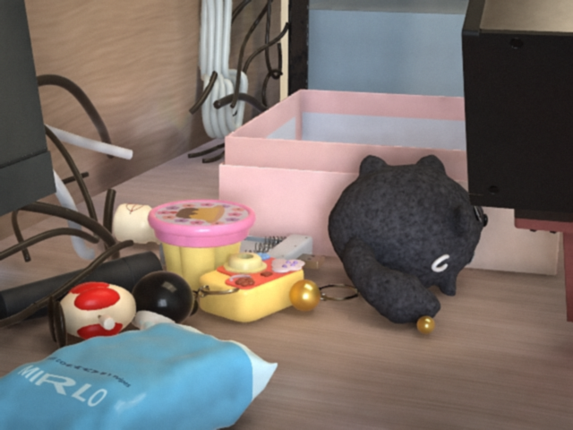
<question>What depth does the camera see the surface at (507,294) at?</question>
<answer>58.0 centimetres</answer>
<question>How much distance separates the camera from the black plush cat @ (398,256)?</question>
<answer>55.9 centimetres</answer>
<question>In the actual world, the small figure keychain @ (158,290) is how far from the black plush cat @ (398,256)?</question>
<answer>12.9 centimetres</answer>
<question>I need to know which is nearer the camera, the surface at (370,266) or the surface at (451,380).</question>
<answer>The surface at (451,380)</answer>
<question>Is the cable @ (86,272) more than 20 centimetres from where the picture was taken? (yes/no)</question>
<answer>Yes</answer>
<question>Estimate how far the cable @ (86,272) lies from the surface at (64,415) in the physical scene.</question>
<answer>17.2 centimetres</answer>
